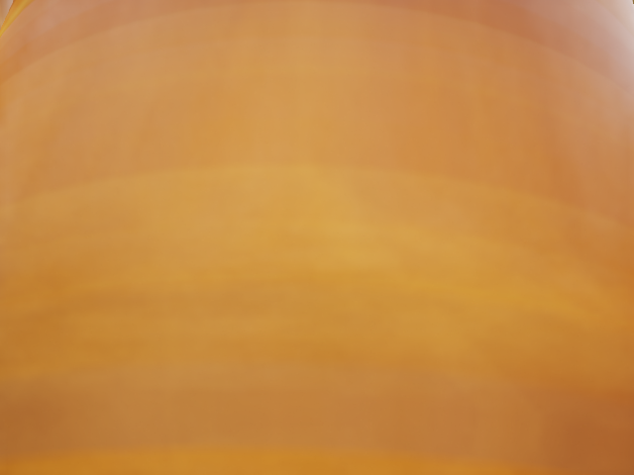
Give the 3D distance separating the spot at (442, 363) and the spot at (496, 471). In cm, please. Use a full sentence. Taking depth into account, the spot at (442, 363) and the spot at (496, 471) are 0.5 cm apart.
Range to the spot at (495, 202), in cm? Use a full sentence. The distance between the camera and the spot at (495, 202) comes out to 3.0 cm.
Estimate the camera's range to the spot at (442, 363). In cm, please. Use a full sentence. The distance between the camera and the spot at (442, 363) comes out to 2.7 cm.
depth from camera for the spot at (500, 126)
In cm, please. Use a full sentence. From the lens, the spot at (500, 126) is about 3.3 cm away.
What's the z-distance of the spot at (455, 69) from the camera, in cm? Use a full sentence. In this image, the depth of the spot at (455, 69) is roughly 3.5 cm.
I want to know how far the spot at (495, 202) is from the spot at (512, 214). In cm, please. Use a full sentence. The vector from the spot at (495, 202) to the spot at (512, 214) has a length of 0.1 cm.
what is distance between the spot at (500, 126) and the spot at (208, 155)
In cm, please. Use a full sentence. The straight-line distance between the spot at (500, 126) and the spot at (208, 155) is 1.4 cm.
Tell me the distance from the viewpoint to the spot at (208, 155). In cm, please. Use a full sentence. The z-distance from the camera to the spot at (208, 155) is 3.1 cm.
